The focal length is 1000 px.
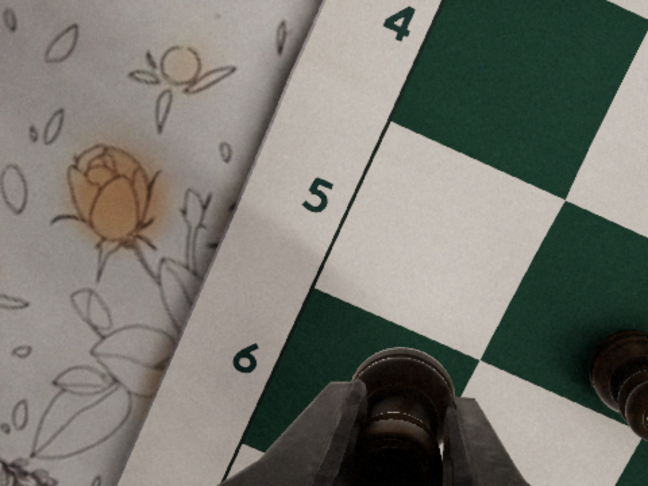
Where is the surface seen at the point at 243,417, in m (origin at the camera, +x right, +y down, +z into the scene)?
(-0.017, 0.036, 0.209)

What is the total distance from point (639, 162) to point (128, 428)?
118 mm

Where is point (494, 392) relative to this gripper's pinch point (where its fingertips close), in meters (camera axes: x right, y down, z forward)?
(0.025, 0.011, 0.062)

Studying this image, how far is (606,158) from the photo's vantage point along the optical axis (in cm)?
19.1

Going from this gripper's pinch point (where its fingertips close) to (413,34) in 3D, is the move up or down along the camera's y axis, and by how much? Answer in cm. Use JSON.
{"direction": "up", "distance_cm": 5.9}

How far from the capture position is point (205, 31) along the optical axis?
19.5 centimetres

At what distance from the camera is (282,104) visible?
0.19 m

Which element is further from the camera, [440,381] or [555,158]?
[555,158]

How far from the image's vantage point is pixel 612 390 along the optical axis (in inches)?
7.49

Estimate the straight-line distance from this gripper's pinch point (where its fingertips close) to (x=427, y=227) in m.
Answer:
0.06

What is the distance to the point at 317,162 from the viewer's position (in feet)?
0.64

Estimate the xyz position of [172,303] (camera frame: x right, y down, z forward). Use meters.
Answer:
(-0.031, 0.012, 0.208)

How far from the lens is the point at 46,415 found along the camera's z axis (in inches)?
8.48

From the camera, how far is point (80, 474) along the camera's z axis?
8.58 inches

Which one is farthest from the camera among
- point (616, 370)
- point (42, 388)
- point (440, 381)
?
point (42, 388)

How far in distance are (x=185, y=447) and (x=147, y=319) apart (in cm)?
2.8

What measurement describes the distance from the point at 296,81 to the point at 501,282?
5.7 centimetres

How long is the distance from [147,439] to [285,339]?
3.7 centimetres

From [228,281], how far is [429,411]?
0.07m

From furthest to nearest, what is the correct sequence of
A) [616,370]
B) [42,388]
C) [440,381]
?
[42,388] > [616,370] > [440,381]

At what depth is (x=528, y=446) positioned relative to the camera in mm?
206

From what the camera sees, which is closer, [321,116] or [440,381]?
[440,381]

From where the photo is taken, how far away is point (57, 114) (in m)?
0.20

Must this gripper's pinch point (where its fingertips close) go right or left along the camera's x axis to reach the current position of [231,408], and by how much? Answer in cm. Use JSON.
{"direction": "left", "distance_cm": 3.0}

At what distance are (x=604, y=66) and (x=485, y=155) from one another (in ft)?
0.09

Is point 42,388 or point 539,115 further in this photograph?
point 42,388

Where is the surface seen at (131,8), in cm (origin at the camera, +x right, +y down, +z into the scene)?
(-3.7, -4.5, 19.6)
